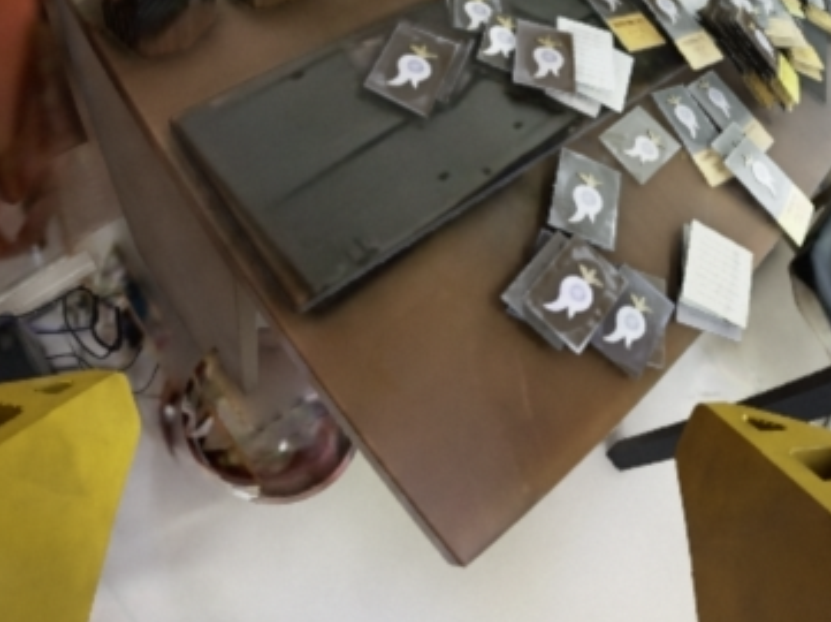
sideways move needed to align with pixel column 641, row 284 in mm? Format: JSON Positive means left.
Answer: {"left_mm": -126}
How far do I shift left or right to line up with the dark grey flat panel located at column 355, row 167 in mm? Format: JSON Use signs: + is left.
Answer: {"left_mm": 38}
For the next grasp on pixel column 323, row 196, shift left or shift right? Format: JSON
Answer: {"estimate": "left"}
